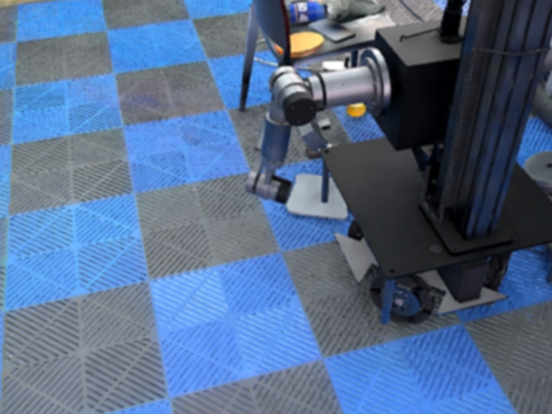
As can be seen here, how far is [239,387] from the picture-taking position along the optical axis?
1.598 metres

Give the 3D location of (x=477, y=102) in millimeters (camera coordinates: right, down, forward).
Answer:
(414, -215, 1305)

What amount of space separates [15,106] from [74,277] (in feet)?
3.295

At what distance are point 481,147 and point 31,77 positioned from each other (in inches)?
80.61

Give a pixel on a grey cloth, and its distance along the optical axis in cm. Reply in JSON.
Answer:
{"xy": [335, 10], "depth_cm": 206.4}

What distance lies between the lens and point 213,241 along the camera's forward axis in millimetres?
1983

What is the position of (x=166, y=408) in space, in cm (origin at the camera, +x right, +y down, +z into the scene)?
(-26.7, 49.1, 156.7)

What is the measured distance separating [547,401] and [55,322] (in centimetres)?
129.3

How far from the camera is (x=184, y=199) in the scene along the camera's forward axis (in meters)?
2.124

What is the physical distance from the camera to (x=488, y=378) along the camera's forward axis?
1595 mm

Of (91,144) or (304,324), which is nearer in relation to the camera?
(304,324)

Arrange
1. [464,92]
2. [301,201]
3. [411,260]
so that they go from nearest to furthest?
1. [464,92]
2. [411,260]
3. [301,201]

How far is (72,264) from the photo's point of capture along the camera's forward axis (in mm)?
1923

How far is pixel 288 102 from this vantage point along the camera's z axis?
1379 mm

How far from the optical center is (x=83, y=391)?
1.601 meters

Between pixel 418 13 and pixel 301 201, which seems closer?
pixel 301 201

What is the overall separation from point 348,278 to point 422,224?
37.5 centimetres

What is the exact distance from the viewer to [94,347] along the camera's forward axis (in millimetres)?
1699

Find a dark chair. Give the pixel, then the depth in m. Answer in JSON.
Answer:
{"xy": [267, 15], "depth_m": 1.925}
